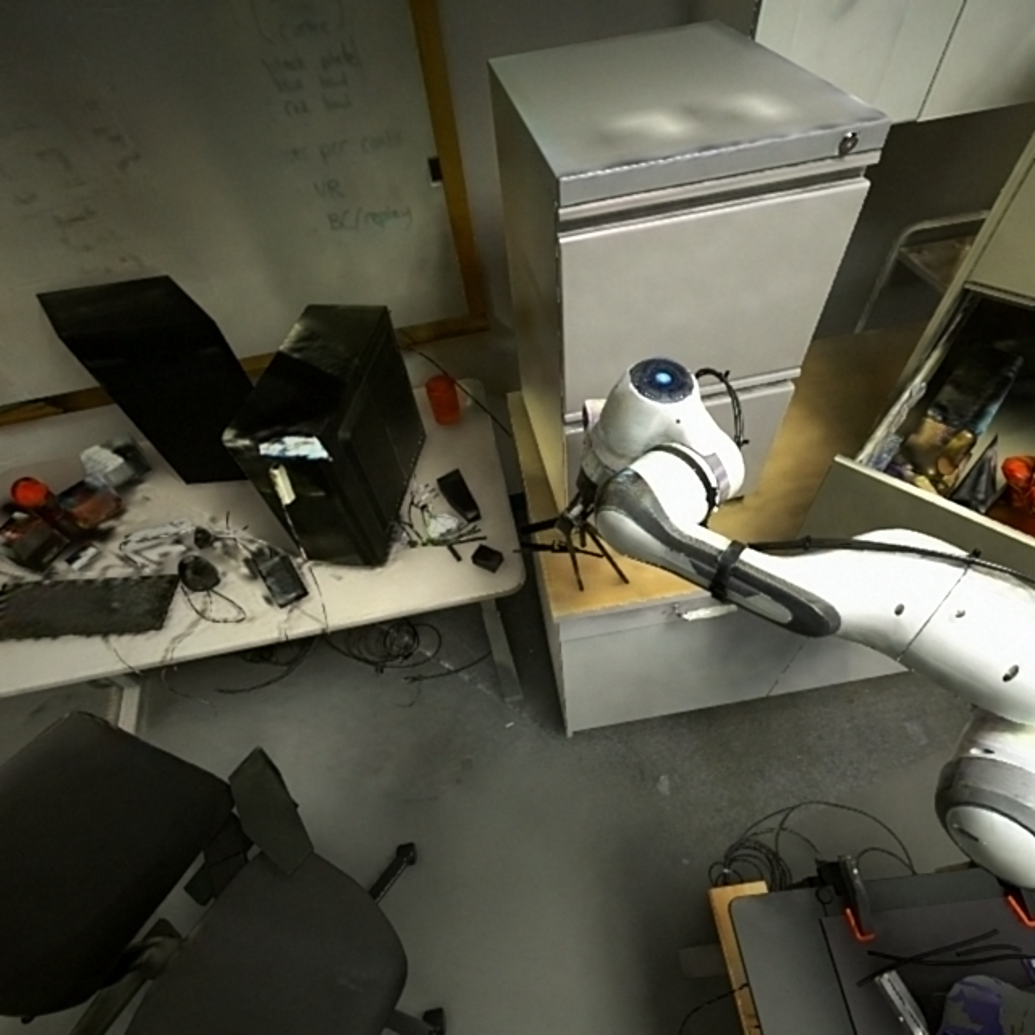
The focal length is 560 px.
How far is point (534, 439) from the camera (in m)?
1.34
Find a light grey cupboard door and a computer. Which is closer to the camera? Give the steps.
Light grey cupboard door: pixel (662, 655), depth ≈ 133.1 cm
Computer: pixel (319, 439), depth ≈ 105.0 cm
Compare the depths: 105.0 < 133.1
Answer: computer
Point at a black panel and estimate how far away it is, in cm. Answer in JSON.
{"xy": [165, 390], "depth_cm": 132.5}
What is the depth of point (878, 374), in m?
1.36
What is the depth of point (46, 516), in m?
1.54
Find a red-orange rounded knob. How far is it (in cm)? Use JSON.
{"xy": [34, 498], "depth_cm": 148.6}
